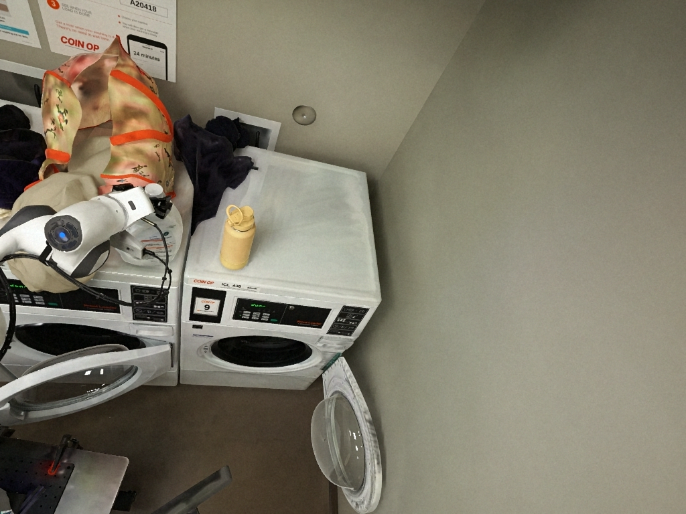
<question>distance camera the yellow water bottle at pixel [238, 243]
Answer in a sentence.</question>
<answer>I'd say 117 cm.</answer>
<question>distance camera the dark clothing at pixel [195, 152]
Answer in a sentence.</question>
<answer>I'd say 136 cm.</answer>
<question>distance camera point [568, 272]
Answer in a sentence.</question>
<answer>I'd say 87 cm.</answer>
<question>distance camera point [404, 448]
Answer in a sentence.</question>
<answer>I'd say 143 cm.</answer>
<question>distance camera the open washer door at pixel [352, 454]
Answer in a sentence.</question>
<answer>I'd say 150 cm.</answer>
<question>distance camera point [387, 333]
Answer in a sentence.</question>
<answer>I'd say 170 cm.</answer>
